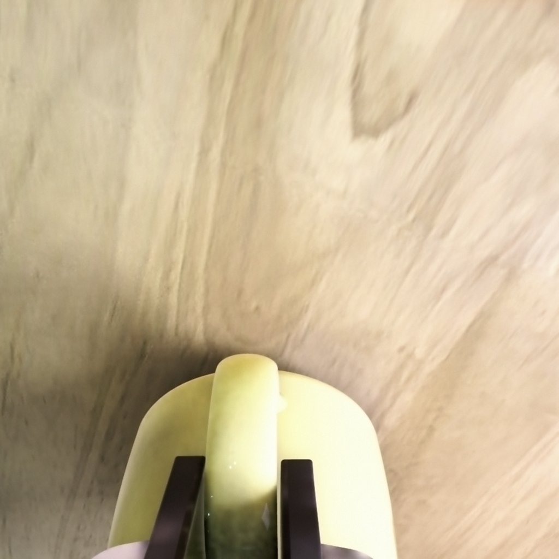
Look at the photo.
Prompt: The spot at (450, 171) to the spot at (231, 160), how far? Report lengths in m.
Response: Close to 0.061 meters.

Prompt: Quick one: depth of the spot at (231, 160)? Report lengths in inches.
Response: 6.7 inches from the camera.

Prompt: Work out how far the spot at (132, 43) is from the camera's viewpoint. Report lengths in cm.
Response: Maybe 15.3 centimeters.

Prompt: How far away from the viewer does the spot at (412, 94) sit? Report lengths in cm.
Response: About 15.4 centimeters from the camera.

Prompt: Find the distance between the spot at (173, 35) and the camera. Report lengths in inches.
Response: 5.9 inches, roughly.

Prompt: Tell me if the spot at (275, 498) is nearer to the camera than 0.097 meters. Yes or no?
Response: no

